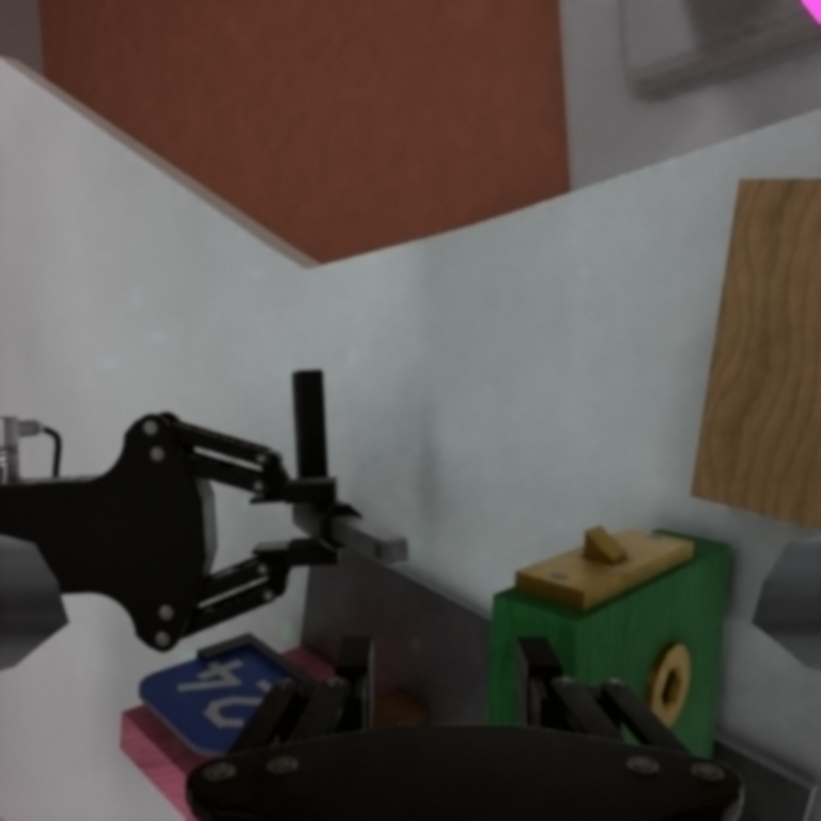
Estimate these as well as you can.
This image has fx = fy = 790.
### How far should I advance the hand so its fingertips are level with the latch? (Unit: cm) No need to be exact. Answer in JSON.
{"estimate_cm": 6}

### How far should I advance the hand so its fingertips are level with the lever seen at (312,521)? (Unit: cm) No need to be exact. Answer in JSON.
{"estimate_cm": 10}

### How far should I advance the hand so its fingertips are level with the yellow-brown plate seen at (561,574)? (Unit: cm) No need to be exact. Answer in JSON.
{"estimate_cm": 5}

